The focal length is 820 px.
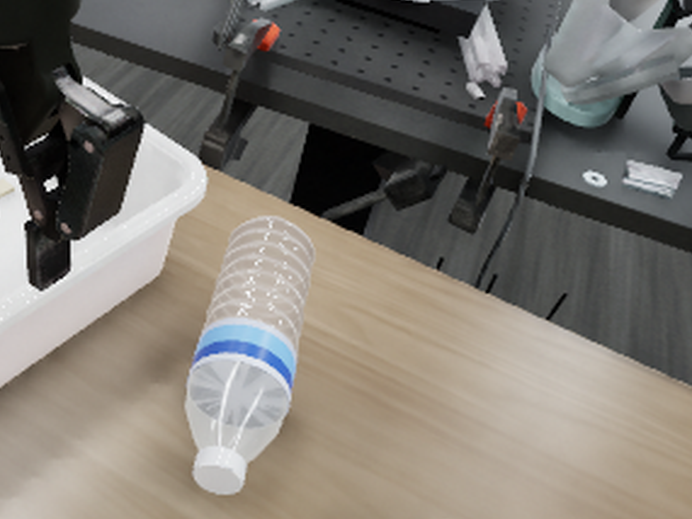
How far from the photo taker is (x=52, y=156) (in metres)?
0.319

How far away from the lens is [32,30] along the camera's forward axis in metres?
0.267

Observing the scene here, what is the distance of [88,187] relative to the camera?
293 mm

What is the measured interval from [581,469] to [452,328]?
12.1 centimetres

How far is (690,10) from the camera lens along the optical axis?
0.716 meters

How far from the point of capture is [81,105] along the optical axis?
0.285m

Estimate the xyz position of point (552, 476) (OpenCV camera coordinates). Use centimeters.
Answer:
(12.1, 13.0, 56.0)

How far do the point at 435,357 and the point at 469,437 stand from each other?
63mm

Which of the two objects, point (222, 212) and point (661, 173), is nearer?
point (222, 212)

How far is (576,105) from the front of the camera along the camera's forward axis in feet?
2.453

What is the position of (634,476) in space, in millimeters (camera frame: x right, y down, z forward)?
(174, 132, 578)

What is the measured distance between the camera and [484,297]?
664 mm

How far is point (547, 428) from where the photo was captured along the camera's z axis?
0.587 meters

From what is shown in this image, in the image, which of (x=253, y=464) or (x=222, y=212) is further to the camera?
(x=222, y=212)

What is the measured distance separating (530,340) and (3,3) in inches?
18.88

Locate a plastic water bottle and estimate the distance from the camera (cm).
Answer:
(222,401), 46.2 cm

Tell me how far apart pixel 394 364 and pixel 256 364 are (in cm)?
14.0
